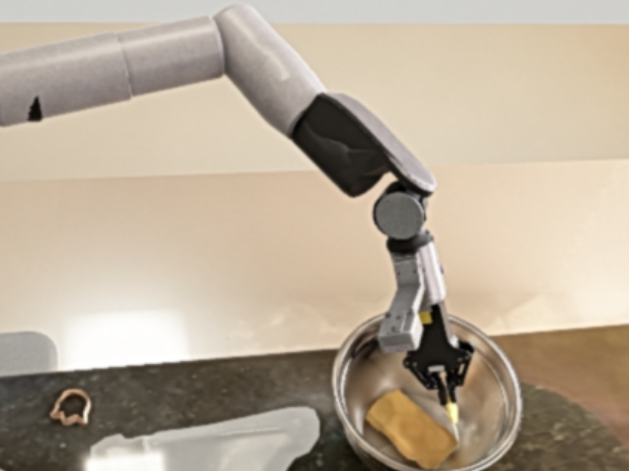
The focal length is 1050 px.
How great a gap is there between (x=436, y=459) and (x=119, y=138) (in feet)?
5.885

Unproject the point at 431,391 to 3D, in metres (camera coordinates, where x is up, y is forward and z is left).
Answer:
(-0.226, 1.518, -0.170)

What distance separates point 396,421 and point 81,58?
64.0 cm

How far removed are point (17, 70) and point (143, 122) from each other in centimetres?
174.3

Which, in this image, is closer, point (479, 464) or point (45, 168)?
point (479, 464)

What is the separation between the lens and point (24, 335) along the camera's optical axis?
2215 mm

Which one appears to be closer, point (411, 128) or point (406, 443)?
point (406, 443)

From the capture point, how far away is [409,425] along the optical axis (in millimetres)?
1462

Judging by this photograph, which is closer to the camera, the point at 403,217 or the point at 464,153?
the point at 403,217

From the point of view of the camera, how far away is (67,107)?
4.372 ft

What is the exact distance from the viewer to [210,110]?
310.0 centimetres

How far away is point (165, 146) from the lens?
298.3 centimetres

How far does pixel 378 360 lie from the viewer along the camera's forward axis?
4.895ft

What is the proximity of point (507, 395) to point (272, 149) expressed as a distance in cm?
172.8

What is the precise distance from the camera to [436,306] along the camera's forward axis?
130.0 cm

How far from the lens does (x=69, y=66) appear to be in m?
1.310

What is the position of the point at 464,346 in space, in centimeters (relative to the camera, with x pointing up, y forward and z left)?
(-14.2, 133.4, -19.1)
